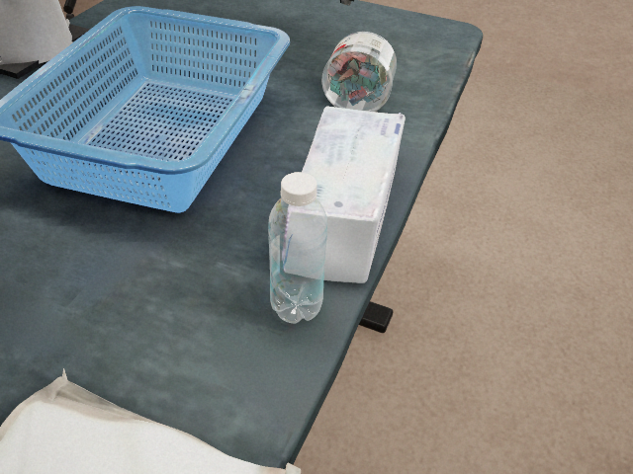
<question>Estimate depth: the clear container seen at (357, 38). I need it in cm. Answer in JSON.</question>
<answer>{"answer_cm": 85.4}</answer>
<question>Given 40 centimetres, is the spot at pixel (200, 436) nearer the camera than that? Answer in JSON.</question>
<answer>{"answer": false}</answer>
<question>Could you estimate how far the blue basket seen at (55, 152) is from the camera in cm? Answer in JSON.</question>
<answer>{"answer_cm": 63.7}</answer>
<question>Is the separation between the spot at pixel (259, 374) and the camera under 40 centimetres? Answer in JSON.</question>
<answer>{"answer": false}</answer>
